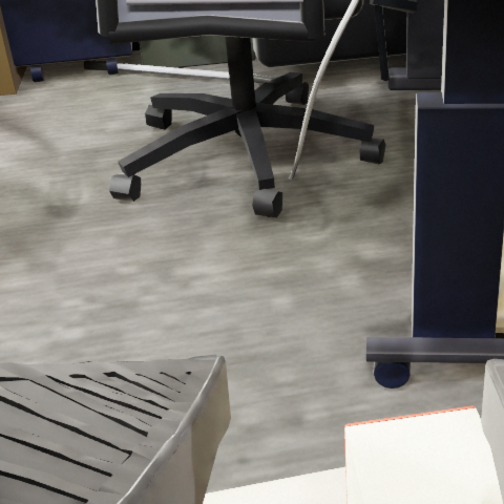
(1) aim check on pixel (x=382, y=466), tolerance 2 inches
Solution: yes
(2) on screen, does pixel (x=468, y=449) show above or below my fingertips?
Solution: below
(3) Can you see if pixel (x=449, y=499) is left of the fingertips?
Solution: no
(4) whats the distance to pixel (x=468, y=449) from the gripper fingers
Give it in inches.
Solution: 2.0 inches
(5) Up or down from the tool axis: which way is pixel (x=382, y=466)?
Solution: down
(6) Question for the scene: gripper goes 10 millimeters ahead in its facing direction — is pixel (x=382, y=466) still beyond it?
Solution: yes
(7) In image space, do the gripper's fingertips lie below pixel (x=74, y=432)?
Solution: no
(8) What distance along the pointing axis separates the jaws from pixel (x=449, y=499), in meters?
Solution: 0.013 meters
